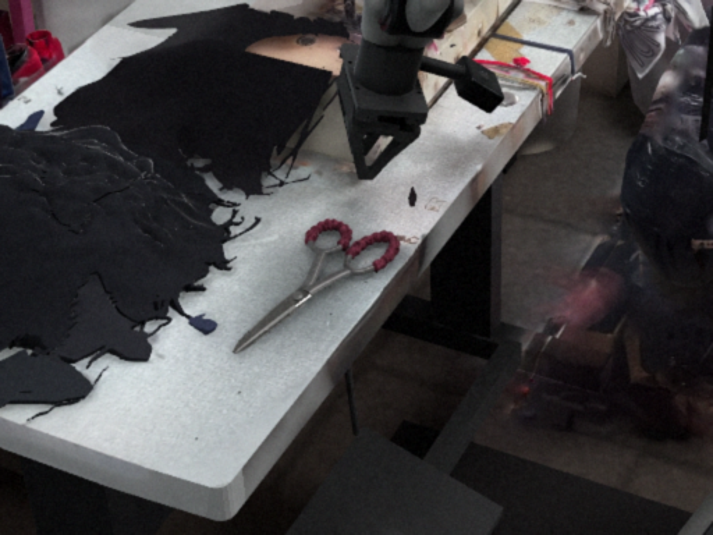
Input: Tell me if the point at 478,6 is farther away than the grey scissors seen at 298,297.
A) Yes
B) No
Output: A
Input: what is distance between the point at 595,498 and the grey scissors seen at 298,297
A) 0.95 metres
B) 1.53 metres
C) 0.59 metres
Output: A
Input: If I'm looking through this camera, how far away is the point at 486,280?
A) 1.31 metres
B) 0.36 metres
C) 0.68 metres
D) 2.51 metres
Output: D
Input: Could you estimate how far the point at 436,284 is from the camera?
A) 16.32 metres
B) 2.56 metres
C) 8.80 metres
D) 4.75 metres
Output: B
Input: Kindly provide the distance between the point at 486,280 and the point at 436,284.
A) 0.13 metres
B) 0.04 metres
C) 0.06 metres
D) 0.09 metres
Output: D
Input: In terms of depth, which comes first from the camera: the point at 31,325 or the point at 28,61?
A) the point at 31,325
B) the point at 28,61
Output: A
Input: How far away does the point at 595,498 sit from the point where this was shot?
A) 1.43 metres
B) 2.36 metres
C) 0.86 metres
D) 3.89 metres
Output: B
